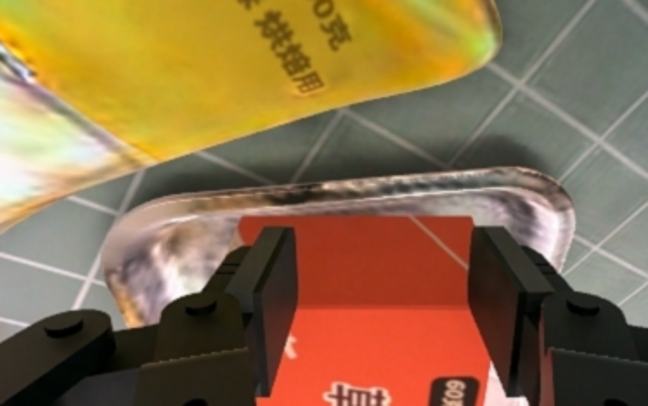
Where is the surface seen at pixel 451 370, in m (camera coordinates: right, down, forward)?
(0.039, 0.051, 0.148)

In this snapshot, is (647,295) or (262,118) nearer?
(262,118)

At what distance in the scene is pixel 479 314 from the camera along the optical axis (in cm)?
11.1

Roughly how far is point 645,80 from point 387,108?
0.301 ft

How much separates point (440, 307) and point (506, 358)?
0.047 meters

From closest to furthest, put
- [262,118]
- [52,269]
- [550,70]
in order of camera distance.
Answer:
1. [262,118]
2. [550,70]
3. [52,269]

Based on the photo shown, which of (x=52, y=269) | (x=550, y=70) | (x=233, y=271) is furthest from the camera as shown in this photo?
(x=52, y=269)

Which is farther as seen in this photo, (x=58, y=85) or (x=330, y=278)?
(x=330, y=278)

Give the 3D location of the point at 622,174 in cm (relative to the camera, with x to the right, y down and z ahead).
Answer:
(12.1, -1.2, 19.2)

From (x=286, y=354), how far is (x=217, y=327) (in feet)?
0.264

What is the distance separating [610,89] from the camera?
0.552 feet

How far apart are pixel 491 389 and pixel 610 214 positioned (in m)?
0.112

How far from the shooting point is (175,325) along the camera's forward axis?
2.98 inches

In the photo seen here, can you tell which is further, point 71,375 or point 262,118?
point 262,118

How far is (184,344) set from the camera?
0.071 meters

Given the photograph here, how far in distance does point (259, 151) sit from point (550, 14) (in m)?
0.104

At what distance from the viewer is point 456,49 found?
13.4 centimetres

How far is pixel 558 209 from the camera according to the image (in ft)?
0.586

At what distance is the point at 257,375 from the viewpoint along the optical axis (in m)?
0.090

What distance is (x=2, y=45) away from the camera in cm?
11.5

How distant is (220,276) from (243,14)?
58 mm

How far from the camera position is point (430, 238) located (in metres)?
0.164

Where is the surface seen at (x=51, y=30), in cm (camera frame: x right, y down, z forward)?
(-5.8, -3.7, 11.4)
